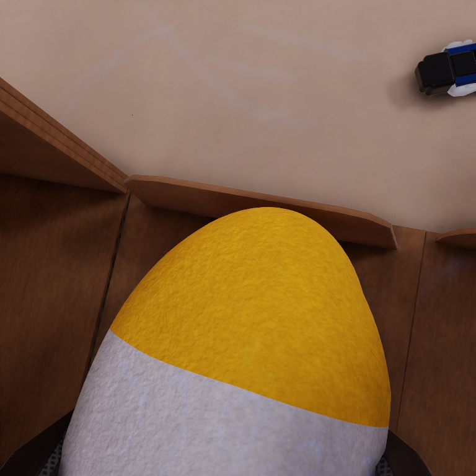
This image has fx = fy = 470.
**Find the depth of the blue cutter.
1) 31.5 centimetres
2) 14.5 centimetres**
2

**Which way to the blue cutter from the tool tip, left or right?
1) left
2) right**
2

